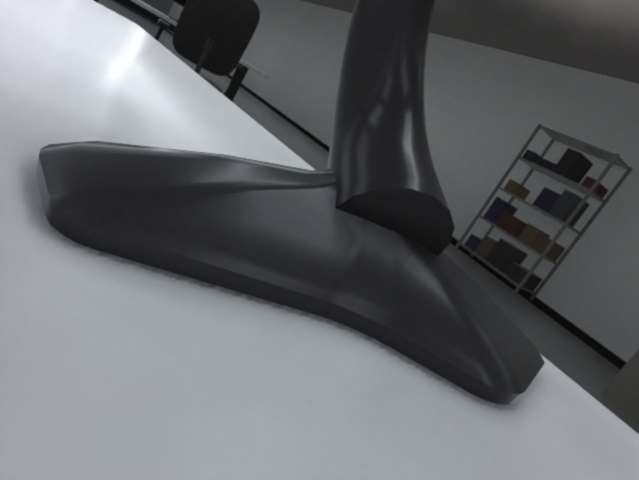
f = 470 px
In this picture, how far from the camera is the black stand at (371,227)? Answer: The z-distance from the camera to the black stand at (371,227) is 14.0 centimetres.
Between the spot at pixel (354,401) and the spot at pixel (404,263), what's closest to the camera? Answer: Of the spot at pixel (354,401) and the spot at pixel (404,263), the lower depth value goes to the spot at pixel (354,401).
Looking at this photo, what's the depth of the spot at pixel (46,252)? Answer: The depth at the spot at pixel (46,252) is 8.6 centimetres.
